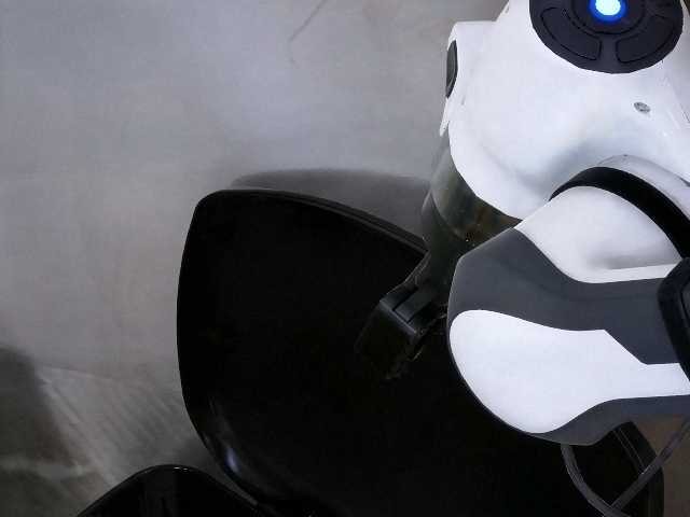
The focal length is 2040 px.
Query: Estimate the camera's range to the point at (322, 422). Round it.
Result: roughly 1.5 m
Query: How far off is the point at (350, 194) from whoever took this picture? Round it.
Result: roughly 1.5 m
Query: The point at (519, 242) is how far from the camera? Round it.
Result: roughly 0.9 m
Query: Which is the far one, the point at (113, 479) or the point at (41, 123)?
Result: the point at (113, 479)
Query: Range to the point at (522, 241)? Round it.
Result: roughly 0.9 m
